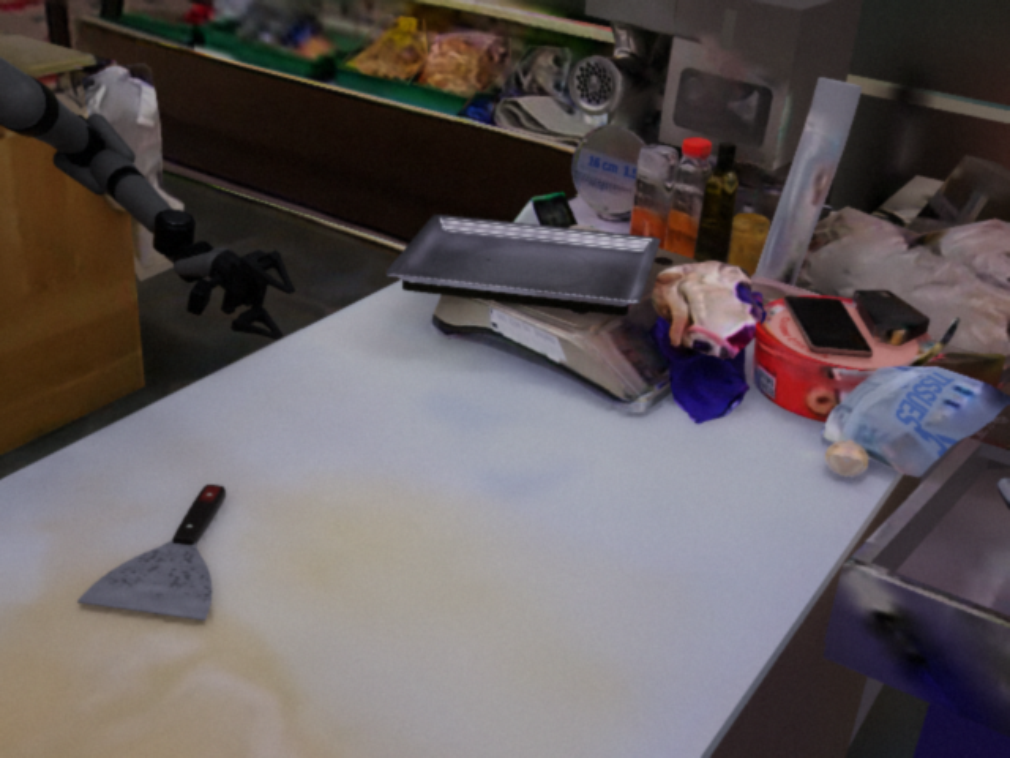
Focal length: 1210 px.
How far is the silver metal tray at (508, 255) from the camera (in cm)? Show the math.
Actual size ≈ 34.4 cm
Edges: (405, 249), (648, 277)
Size in the image = √((648 − 405)² + (277 − 249)²) = 245 px
Distance = focal length × actual size ÷ size in the image = 1210 × 34.4 ÷ 245 = 169.9 cm
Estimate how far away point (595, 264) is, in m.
1.711
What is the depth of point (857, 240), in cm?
190.2
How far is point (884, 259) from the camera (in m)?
1.866
